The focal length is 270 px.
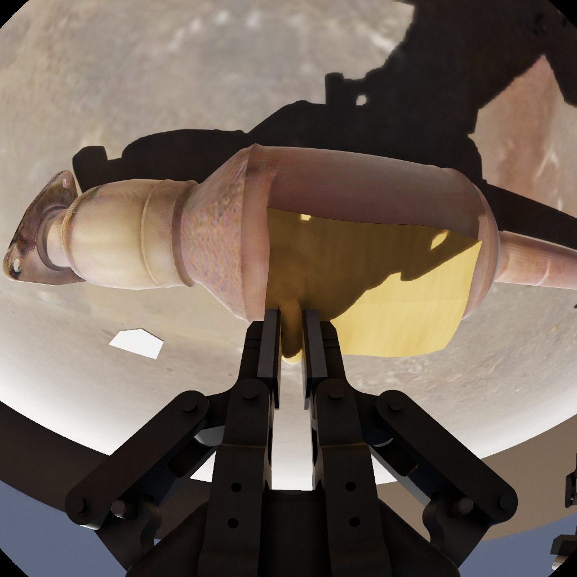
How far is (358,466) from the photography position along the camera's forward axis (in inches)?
2.06

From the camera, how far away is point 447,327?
135 mm

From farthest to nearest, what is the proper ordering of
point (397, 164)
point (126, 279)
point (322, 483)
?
point (126, 279), point (397, 164), point (322, 483)

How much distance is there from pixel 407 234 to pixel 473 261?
0.046 metres

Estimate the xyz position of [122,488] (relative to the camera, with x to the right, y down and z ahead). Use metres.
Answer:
(-0.044, 0.053, 0.047)

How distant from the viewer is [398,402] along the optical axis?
7.0 centimetres

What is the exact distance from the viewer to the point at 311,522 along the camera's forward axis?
0.149 ft

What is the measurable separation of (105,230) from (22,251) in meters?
0.095

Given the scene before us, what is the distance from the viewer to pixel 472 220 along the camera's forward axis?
118 mm

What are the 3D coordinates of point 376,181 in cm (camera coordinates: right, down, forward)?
(4.3, -5.3, 12.1)

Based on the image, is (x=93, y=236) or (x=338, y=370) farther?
(x=93, y=236)

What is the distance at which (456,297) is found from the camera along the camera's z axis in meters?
0.123

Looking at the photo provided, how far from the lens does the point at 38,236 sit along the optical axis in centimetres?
14.6

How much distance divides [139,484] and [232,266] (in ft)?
0.320

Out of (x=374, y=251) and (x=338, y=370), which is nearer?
(x=338, y=370)

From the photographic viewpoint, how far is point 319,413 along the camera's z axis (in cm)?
7.0

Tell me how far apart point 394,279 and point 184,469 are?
0.115 m
